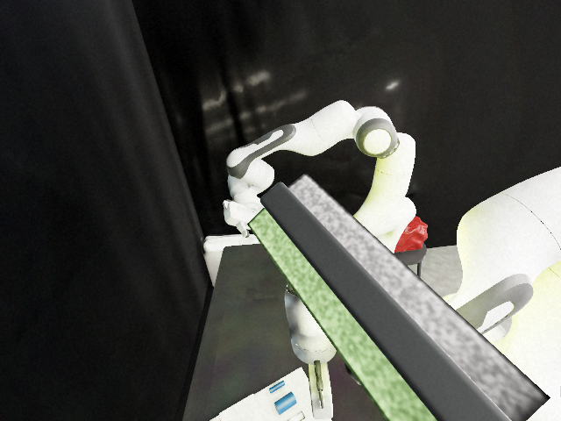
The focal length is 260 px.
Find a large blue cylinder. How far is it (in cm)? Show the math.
Position in the image: (290, 400)
Edges: (276, 409), (295, 396)
Size in pixels = √((295 - 276)² + (409 - 396)²) = 23 px
True size ≈ 6.1 cm
Depth = focal length · true size / size in pixels = 260 · 6.1 / 23 = 69.0 cm
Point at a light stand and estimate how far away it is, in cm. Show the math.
Position in the image: (382, 322)
Edges: (345, 363), (421, 279)
Size in pixels = √((421 - 345)² + (363 - 279)²) = 113 px
True size ≈ 13.7 cm
Depth = focal length · true size / size in pixels = 260 · 13.7 / 113 = 31.5 cm
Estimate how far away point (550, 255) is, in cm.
32.4
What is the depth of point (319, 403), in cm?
42.2
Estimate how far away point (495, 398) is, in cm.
25.3
